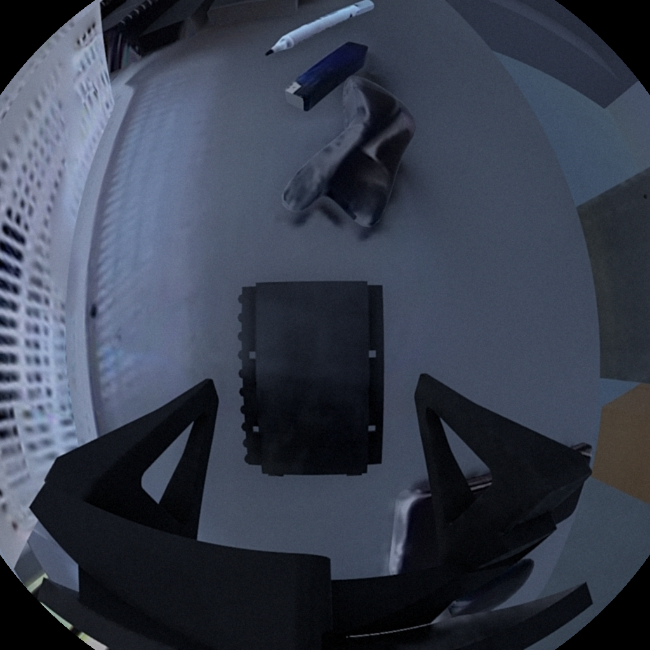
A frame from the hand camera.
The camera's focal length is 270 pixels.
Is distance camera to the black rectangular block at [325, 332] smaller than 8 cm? Nope
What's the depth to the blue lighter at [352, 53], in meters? From where the picture was taken, the blue lighter at [352, 53] is about 0.129 m away.
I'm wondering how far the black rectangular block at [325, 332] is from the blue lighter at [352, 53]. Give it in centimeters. As the crow flies, the blue lighter at [352, 53] to the black rectangular block at [325, 332] is 20.2 cm.
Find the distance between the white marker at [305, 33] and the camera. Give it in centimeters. Looking through the camera, the white marker at [305, 33] is about 13.1 cm away.
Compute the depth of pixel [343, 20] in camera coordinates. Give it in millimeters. Pixel [343, 20] sits 140 mm from the camera.
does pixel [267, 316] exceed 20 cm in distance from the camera Nope
